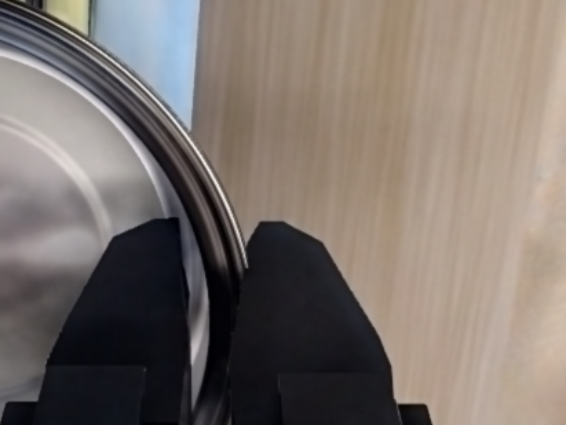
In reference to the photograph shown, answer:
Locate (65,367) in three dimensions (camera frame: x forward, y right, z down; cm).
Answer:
(11.1, -2.5, 1.8)

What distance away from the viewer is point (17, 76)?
0.515 feet

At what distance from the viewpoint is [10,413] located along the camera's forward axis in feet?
0.376

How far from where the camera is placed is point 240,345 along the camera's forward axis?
12.0cm

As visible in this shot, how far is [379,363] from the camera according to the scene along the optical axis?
119mm

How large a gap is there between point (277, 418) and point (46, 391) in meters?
0.026

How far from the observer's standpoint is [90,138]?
0.161 meters

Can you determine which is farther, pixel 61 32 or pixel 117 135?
pixel 117 135

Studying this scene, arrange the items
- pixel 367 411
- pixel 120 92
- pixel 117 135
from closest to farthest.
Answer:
pixel 367 411 < pixel 120 92 < pixel 117 135

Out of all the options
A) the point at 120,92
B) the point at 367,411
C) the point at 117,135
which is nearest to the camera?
the point at 367,411

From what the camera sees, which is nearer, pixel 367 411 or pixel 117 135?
pixel 367 411

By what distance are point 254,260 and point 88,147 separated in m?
0.041

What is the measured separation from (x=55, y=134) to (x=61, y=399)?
0.065 m

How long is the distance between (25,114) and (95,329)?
2.09 inches

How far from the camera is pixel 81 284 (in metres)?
0.168

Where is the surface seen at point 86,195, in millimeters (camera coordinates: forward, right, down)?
(163, -34, -3)

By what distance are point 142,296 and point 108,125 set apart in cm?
4.4

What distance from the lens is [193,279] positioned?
16.8 cm

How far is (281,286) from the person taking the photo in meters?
0.132

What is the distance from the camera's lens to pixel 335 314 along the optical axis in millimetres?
127

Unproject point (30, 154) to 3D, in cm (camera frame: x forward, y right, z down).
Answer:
(16.1, -4.2, -1.0)

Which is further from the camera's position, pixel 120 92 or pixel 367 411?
pixel 120 92

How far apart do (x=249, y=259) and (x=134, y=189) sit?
3.5cm
